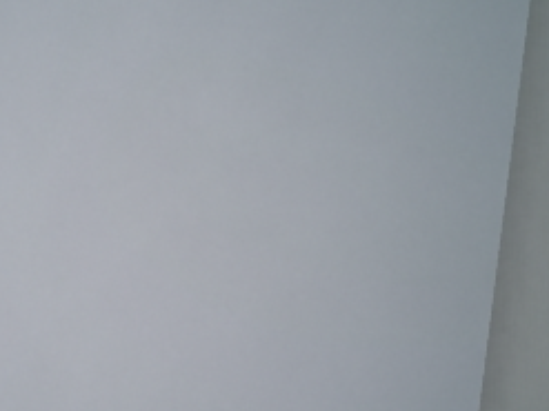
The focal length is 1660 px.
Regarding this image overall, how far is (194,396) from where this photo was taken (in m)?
0.195

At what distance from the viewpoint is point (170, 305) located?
0.204 metres

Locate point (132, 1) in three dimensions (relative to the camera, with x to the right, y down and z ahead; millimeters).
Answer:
(-20, -29, 239)

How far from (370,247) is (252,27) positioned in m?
0.042

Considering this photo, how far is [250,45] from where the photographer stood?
0.767 ft

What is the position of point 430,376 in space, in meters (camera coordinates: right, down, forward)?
(0.018, 0.020, 0.198)

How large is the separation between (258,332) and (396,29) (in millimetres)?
56

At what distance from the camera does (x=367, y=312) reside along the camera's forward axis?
0.204 m

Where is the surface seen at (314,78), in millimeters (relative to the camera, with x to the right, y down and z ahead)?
(5, -17, 230)

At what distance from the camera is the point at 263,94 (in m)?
0.228

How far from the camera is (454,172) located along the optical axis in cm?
21.9

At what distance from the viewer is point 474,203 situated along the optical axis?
0.216 m

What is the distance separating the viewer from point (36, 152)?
8.65 inches

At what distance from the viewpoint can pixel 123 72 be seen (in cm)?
23.0
